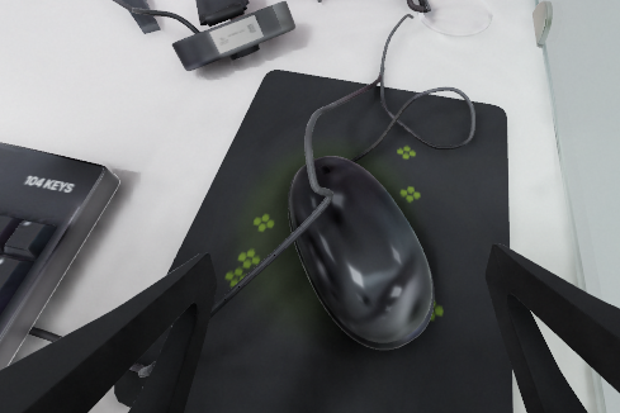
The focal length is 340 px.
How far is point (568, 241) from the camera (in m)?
0.198
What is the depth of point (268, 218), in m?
0.203
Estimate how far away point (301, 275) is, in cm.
18.6
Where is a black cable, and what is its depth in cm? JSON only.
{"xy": [132, 9], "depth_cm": 26.9}
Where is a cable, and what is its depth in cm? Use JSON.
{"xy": [307, 224], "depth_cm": 15.2}
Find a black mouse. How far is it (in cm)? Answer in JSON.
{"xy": [391, 298], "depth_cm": 15.1}
